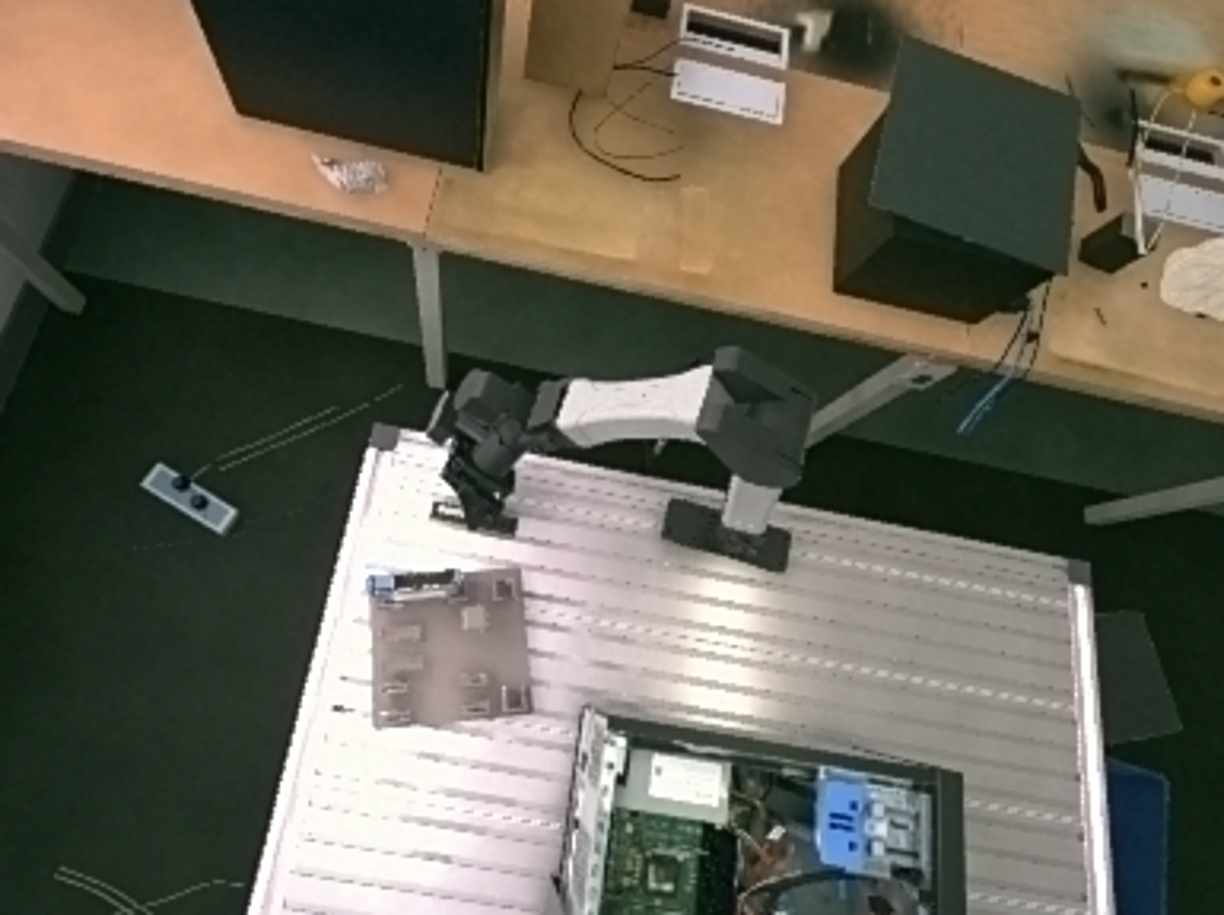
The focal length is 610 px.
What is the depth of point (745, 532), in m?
0.81
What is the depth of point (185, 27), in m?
1.17
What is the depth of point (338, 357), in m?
1.83
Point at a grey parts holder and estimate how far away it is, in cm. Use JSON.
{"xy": [453, 671], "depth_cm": 86.9}
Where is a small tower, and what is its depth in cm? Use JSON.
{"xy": [942, 281], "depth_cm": 110.0}
